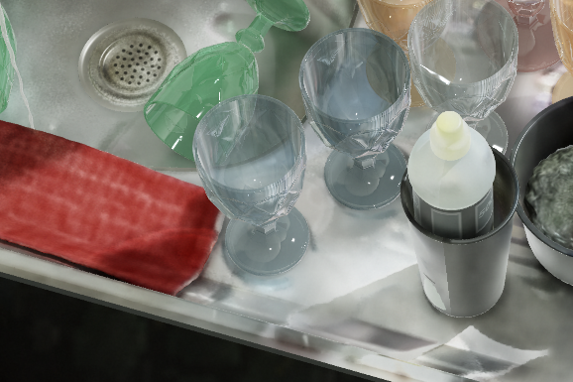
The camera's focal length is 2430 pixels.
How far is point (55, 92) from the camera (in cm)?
206.8
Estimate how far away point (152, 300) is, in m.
1.768
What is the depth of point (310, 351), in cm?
174.4
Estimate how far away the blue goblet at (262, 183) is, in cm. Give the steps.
Actual size ≈ 7.1 cm
Endpoints: (208, 196), (305, 174)
Apparent size = √((305 - 208)² + (196 - 174)²) = 99 px
Distance = focal length · actual size / apparent size = 2430 · 7.1 / 99 = 174.3 cm
